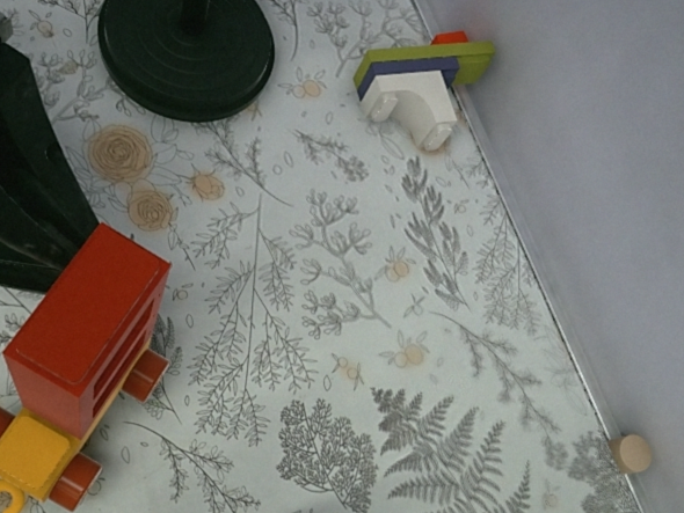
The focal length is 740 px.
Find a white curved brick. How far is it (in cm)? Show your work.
Position in the image: (394, 100)
Opposite edges: (374, 78), (455, 123)
Span in pixels = sqrt((455 - 374)^2 + (123 - 78)^2) = 93 px
Physical span: about 6.1 cm
Depth = focal length * physical span / span in pixels = 740 * 6.1 / 93 = 48.5 cm
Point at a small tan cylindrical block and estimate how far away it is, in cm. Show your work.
Position in the image: (632, 459)
Opposite edges: (624, 436), (639, 471)
Span in pixels = sqrt((639 - 624)^2 + (471 - 436)^2) = 38 px
Physical span: about 2.4 cm
Depth = focal length * physical span / span in pixels = 740 * 2.4 / 38 = 46.7 cm
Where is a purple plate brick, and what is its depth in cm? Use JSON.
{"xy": [378, 68], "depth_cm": 48.1}
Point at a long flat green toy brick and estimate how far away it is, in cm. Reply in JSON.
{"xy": [474, 66], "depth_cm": 51.4}
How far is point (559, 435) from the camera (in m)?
0.474
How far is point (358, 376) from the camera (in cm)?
45.0
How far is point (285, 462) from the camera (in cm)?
42.3
